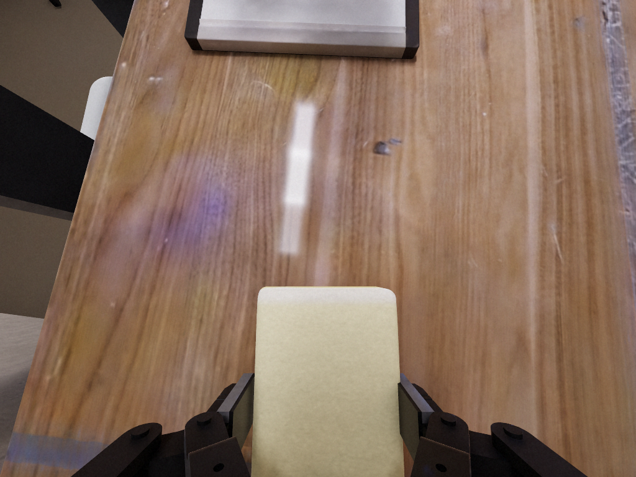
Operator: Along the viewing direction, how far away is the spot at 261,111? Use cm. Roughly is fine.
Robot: 21 cm
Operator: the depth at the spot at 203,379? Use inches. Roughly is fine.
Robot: 7 in
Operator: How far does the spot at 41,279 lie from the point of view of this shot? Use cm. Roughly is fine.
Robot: 105 cm
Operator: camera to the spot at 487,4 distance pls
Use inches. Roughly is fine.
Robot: 9 in
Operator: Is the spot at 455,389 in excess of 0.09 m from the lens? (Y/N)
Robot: Y
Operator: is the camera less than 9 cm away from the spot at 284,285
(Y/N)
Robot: N
